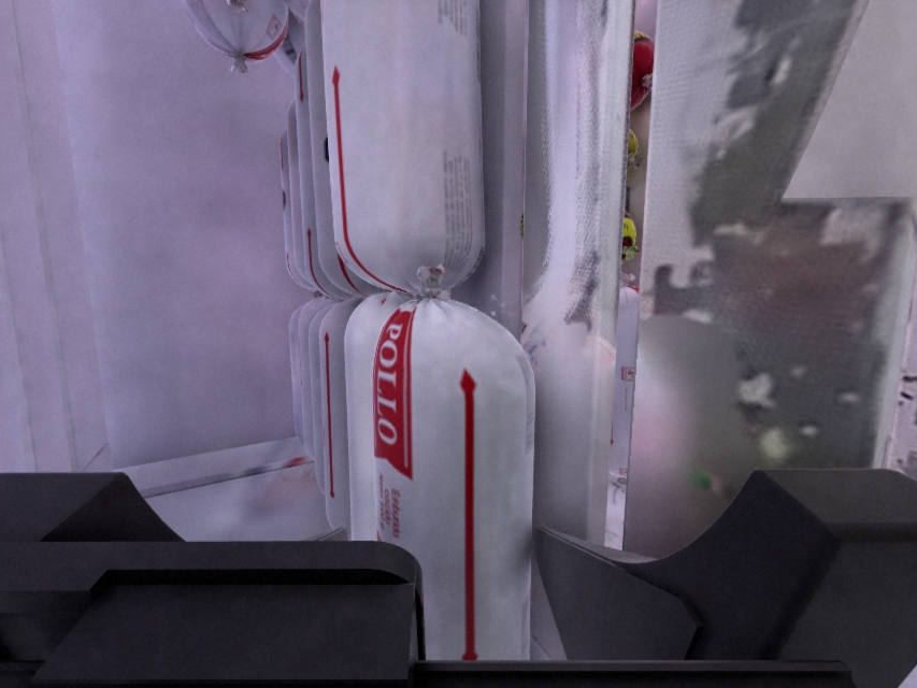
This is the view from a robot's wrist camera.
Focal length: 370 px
Along the line the hand is pointing, how far ahead of the fingertips does the point at (24, 77) lie? No need to be exact. -> 21 cm
What planar move lines the claw up with the point at (24, 77), no forward motion? No need to be exact. -> 30 cm to the left, 20 cm up
